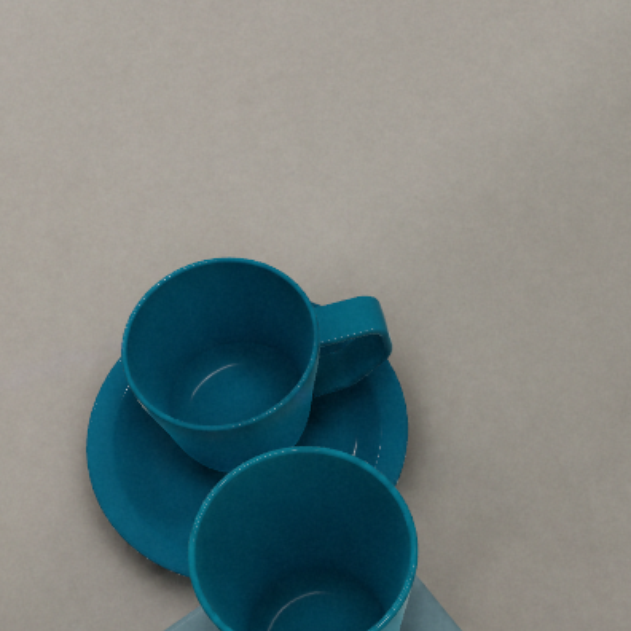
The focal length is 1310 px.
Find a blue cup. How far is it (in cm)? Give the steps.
Pixel: (185, 349)
Opposite edges: (159, 425), (303, 291)
Apparent size = √((303 - 159)² + (425 - 291)²) = 197 px
True size ≈ 5.6 cm
Distance = focal length × true size / apparent size = 1310 × 5.6 / 197 = 37.2 cm
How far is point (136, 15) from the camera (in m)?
0.482
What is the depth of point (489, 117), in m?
0.443
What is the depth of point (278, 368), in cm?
40.3
